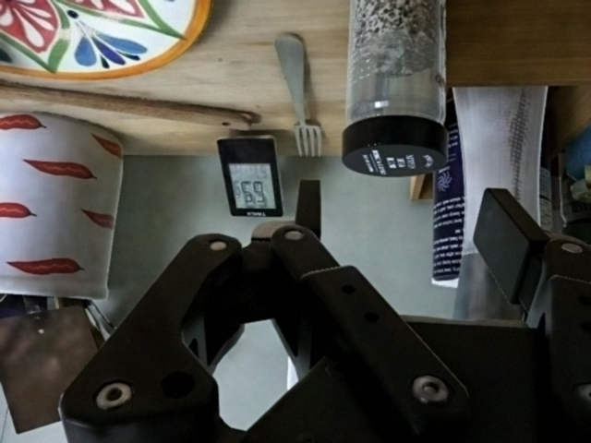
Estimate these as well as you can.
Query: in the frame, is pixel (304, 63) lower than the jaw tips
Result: No
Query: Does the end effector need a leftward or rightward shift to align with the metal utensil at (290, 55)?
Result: Left
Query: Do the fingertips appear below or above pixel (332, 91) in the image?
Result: Below
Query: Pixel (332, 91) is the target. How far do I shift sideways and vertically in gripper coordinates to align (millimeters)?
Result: Left: 12 millimeters; down: 18 millimeters
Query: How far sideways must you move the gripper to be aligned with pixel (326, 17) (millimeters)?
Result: Left: 21 millimeters
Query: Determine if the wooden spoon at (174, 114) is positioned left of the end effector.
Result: Yes
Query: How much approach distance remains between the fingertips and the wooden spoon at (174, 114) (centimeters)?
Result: About 27.2 centimeters
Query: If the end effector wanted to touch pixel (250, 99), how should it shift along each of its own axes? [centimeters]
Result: Left: 8.1 centimeters; down: 2.9 centimeters; forward: 26.1 centimeters
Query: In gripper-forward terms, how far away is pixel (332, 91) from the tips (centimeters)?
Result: About 24.3 centimeters
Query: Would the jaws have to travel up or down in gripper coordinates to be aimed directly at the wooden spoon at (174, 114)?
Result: Down
